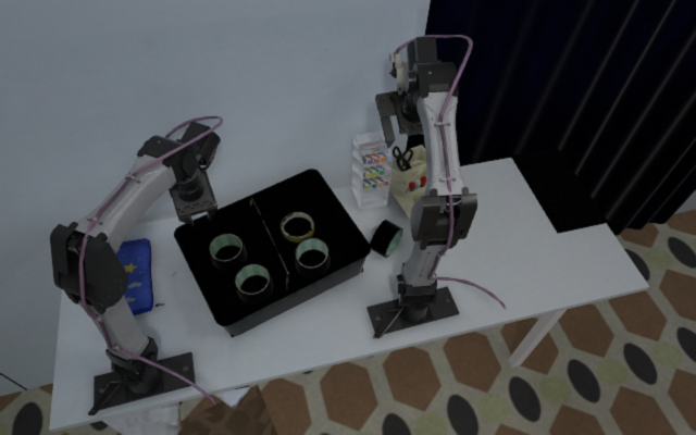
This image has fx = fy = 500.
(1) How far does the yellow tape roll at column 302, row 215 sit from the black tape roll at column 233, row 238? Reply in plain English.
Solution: Approximately 0.19 m.
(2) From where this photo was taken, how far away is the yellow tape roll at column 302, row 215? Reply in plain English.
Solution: Approximately 1.34 m.
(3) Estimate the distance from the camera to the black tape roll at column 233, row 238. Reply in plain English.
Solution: It's 1.26 m away.
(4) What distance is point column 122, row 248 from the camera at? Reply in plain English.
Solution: Approximately 1.27 m.
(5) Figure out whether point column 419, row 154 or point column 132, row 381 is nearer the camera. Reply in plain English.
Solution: Point column 132, row 381, it seems.
